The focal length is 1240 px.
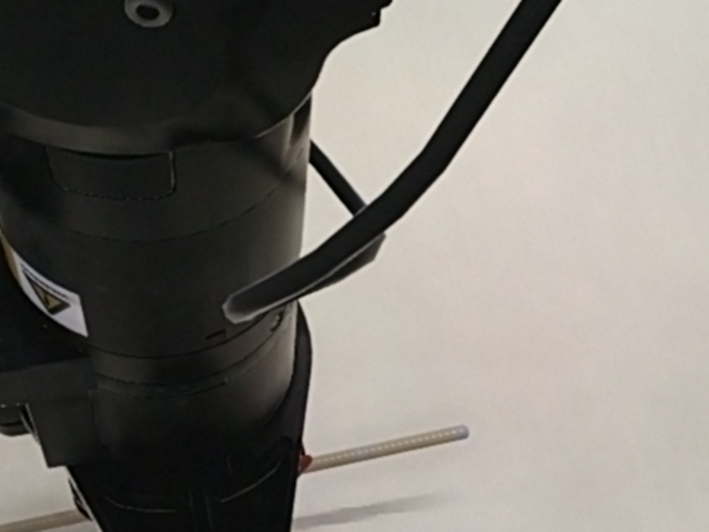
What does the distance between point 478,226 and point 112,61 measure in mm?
319

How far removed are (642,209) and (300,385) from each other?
0.232 m

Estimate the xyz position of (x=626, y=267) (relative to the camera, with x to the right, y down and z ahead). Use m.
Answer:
(0.101, 0.001, 0.459)

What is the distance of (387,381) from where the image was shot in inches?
16.79

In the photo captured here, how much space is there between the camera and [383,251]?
453 millimetres

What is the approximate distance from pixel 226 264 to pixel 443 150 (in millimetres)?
83

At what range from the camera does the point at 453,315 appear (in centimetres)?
44.2

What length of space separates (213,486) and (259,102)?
13.3cm

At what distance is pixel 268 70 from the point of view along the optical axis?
0.504 ft

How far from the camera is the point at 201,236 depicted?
0.643 ft

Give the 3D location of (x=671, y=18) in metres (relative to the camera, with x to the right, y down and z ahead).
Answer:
(0.135, -0.105, 0.526)

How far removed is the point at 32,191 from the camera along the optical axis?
0.188 m

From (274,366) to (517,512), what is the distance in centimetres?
17.4

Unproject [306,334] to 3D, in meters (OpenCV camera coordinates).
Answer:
(-0.011, 0.016, 0.290)

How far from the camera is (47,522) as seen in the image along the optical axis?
1.149ft

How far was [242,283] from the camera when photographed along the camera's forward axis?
0.216 metres

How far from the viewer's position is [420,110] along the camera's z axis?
48.9 cm
